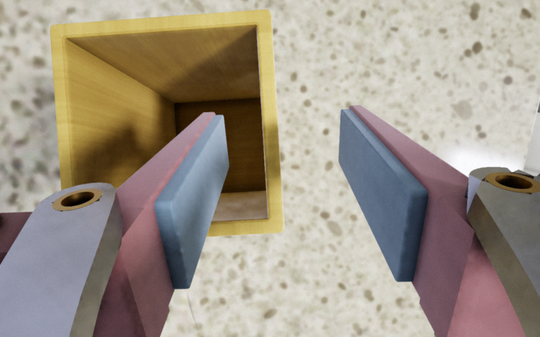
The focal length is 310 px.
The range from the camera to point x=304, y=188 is 26 centimeters.
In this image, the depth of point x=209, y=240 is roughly 26 centimeters.
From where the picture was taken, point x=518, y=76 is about 25 centimeters away.
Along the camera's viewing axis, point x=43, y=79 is 26 centimeters out.
